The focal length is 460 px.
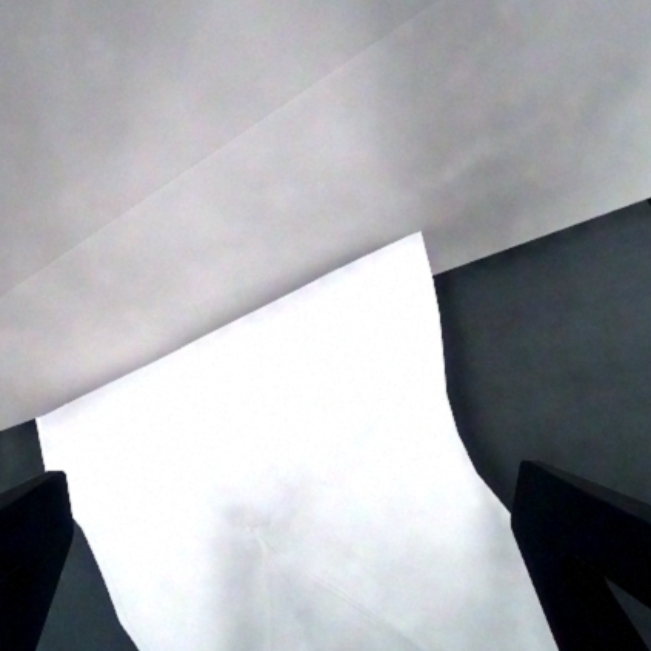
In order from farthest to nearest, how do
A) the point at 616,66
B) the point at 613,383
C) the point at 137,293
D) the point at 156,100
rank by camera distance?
the point at 613,383 > the point at 137,293 > the point at 616,66 > the point at 156,100

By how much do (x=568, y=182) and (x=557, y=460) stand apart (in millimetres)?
71

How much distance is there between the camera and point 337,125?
0.08 meters

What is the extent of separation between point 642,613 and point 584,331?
2.63 inches

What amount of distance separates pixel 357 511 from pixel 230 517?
40 millimetres

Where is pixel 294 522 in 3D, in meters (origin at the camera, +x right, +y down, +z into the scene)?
(-0.008, 0.044, 0.110)

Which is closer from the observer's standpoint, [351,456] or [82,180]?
[82,180]

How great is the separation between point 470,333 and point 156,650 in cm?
12.8

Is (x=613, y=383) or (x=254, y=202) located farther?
(x=613, y=383)

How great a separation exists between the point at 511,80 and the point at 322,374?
6.8 cm

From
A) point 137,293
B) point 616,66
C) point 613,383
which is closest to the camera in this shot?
point 616,66

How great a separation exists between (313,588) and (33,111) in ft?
0.35

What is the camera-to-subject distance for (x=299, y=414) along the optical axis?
10.8cm

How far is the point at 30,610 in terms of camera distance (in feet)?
0.23

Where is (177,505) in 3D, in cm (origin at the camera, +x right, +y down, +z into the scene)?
(-4.0, 4.8, 12.5)

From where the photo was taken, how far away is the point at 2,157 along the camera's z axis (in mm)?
60

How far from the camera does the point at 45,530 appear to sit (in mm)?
73

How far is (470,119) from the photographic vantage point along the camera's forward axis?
0.275ft

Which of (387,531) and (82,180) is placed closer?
(82,180)

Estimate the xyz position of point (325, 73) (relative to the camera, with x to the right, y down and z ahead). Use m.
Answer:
(0.000, -0.037, 0.066)

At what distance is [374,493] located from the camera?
102 mm

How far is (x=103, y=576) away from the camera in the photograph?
147 millimetres

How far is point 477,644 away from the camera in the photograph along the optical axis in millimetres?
92
